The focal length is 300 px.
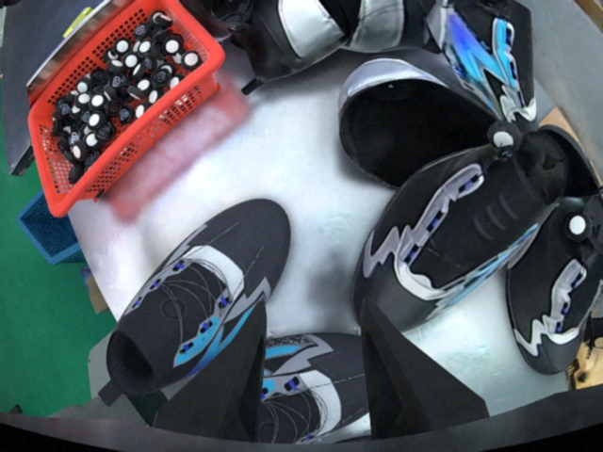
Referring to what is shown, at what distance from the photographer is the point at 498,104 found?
23.1 centimetres

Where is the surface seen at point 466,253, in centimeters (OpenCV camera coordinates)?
(14.5, 2.4, 23.2)

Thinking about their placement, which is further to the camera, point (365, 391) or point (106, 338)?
point (106, 338)

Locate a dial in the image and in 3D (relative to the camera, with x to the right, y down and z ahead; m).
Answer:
[159, 78], at (-0.191, -0.198, 0.335)

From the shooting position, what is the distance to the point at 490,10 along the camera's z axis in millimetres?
195

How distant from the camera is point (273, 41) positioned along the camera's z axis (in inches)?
11.34

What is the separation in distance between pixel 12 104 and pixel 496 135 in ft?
2.82

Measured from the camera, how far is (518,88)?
0.22 m

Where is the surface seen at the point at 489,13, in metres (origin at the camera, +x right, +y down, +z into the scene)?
(0.184, -0.208, 0.197)

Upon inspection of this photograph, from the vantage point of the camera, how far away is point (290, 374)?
26.6 centimetres

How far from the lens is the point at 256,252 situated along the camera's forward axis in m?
0.30

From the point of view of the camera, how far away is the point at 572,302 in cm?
21.8

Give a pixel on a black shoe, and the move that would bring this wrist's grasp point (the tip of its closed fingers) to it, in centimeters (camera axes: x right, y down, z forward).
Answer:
(474, 229), offset (13.9, -3.6, 8.5)

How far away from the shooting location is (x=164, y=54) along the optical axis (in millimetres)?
342

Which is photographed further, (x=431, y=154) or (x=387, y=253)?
(x=431, y=154)

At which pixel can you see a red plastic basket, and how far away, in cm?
[204,83], 31.7 cm

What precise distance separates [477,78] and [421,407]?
0.29m

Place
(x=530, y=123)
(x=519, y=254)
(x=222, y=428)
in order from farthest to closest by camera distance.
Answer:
(x=519, y=254) > (x=530, y=123) > (x=222, y=428)

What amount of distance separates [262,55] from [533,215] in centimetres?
31.9

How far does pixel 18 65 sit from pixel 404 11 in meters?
0.84
